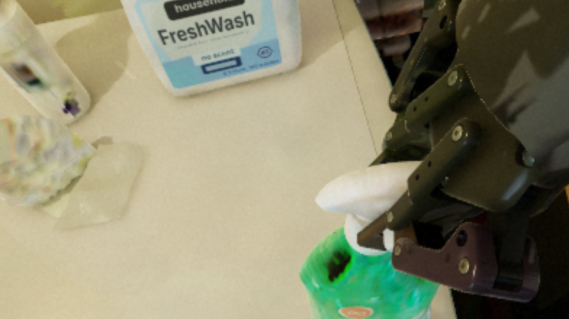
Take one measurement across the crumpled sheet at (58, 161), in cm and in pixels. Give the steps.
Real span ≈ 11.6 cm
Opposite edges: (44, 210), (68, 129)
Span in pixels = sqrt((68 - 44)^2 + (210 - 129)^2) = 84 px
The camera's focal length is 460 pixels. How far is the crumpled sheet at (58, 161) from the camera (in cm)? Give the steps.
Depth = focal length * real span / span in pixels = 460 * 11.6 / 84 = 63.5 cm
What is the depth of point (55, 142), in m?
0.57
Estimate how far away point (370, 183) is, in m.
0.22
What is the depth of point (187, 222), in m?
0.59
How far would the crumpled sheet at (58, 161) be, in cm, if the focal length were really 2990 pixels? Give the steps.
Depth = focal length * real span / span in pixels = 2990 * 11.6 / 84 = 412.9 cm
